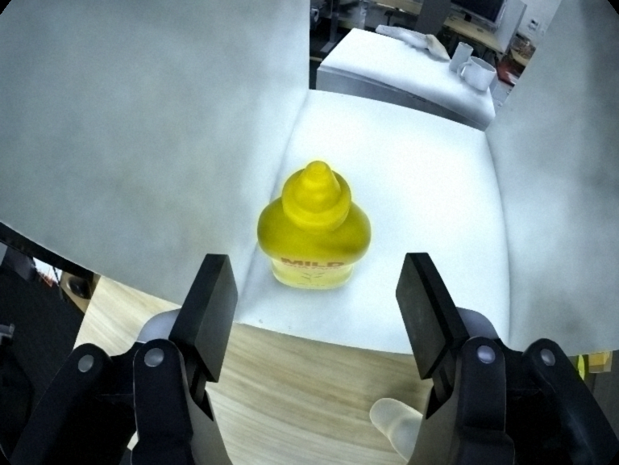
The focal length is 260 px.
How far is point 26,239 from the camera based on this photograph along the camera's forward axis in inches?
10.44

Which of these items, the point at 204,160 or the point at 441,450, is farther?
the point at 204,160

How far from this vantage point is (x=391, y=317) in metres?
0.26

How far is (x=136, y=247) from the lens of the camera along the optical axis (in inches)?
3.74

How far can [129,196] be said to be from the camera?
85mm

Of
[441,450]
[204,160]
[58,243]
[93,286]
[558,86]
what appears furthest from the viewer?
[93,286]

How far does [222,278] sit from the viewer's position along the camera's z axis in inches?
3.03

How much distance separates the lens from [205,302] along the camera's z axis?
6.4 cm

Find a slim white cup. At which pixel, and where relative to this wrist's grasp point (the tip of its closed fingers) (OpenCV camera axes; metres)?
[463, 57], offset (0.453, -0.528, 0.460)

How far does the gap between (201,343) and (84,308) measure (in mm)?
868

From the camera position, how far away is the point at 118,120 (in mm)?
69

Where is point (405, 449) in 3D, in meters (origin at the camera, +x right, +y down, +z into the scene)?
(0.072, 0.162, 0.138)

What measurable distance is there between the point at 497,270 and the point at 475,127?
42.4cm

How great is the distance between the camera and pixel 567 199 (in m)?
0.18

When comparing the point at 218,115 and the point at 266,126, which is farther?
the point at 266,126

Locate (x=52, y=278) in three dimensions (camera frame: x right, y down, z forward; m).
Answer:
(-0.898, 0.162, 0.584)

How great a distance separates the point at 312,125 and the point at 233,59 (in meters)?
0.25

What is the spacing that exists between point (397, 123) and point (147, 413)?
440mm
